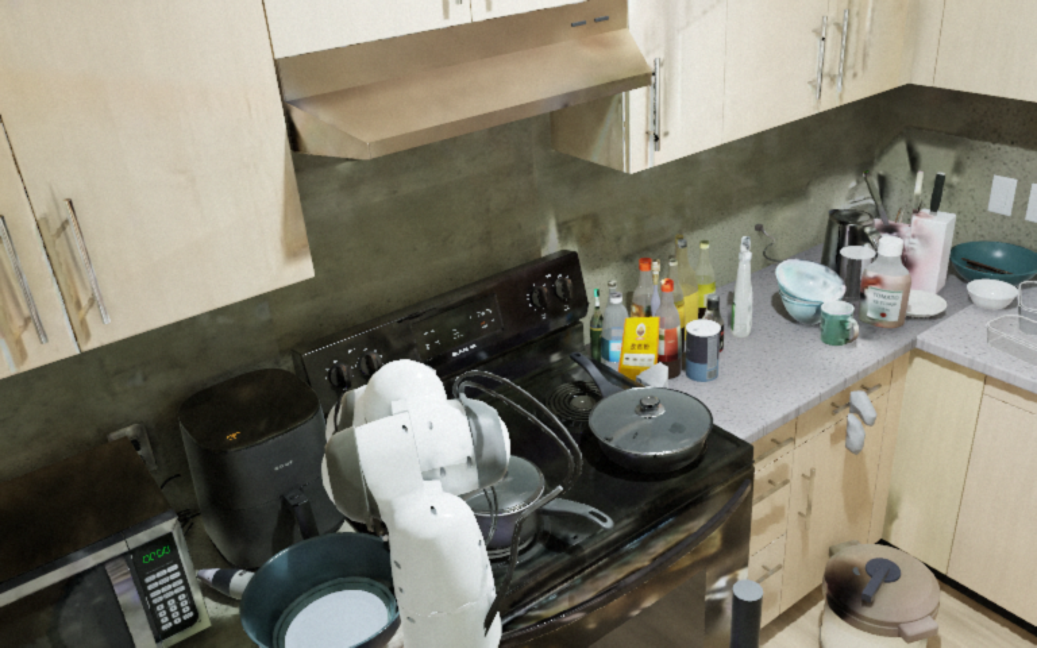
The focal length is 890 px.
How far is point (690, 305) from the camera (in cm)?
245.2
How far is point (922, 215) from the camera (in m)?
2.592
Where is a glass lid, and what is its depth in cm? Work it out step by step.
Position in the image: (666, 423)
Edges: (588, 416), (712, 427)
Apparent size = √((712 − 588)² + (427 − 416)²) = 124 px
Real size ≈ 26.8 cm
Distance = focal length × real size / apparent size = 890 × 26.8 / 124 = 192.4 cm
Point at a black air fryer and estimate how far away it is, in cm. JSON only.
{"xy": [251, 462], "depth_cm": 168.4}
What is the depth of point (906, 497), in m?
2.678
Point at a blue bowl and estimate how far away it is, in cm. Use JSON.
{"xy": [347, 558], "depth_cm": 168.9}
